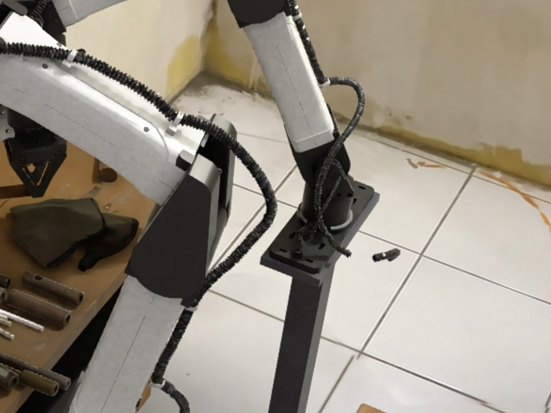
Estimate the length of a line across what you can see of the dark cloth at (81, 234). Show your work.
Real span: about 15.2 cm
Opposite edges: (12, 236), (136, 233)
Span in pixels = sqrt((136 - 12)^2 + (236 - 233)^2) = 124 px
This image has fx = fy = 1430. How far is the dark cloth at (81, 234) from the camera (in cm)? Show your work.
Depth = focal length * real span / span in pixels = 1430 * 15.2 / 124 = 175.3 cm
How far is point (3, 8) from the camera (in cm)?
112.4
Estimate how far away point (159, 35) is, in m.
2.679
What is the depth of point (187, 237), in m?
1.123
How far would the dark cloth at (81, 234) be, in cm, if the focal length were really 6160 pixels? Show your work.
Depth = focal length * real span / span in pixels = 6160 * 15.2 / 124 = 755.1 cm
